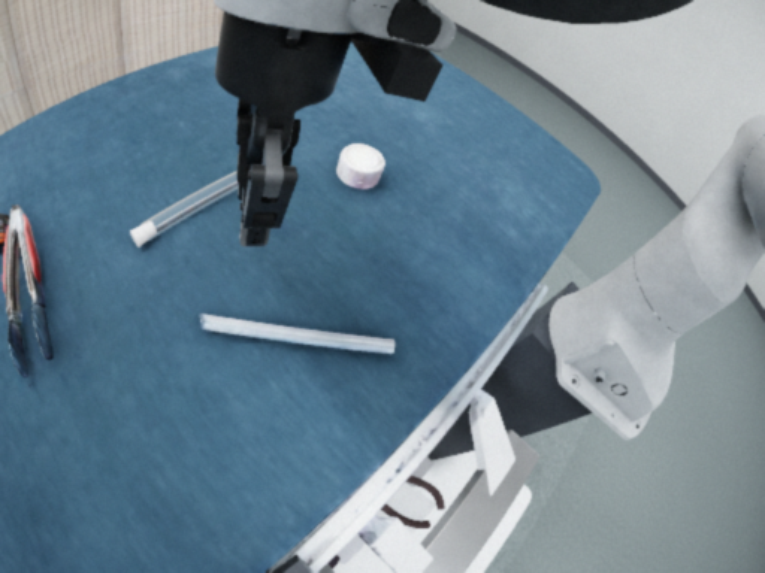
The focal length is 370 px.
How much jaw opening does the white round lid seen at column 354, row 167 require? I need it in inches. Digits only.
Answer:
2.2
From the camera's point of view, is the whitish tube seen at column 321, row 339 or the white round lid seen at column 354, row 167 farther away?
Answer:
white round lid
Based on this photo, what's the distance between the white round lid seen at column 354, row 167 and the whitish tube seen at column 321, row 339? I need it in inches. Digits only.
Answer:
8.8
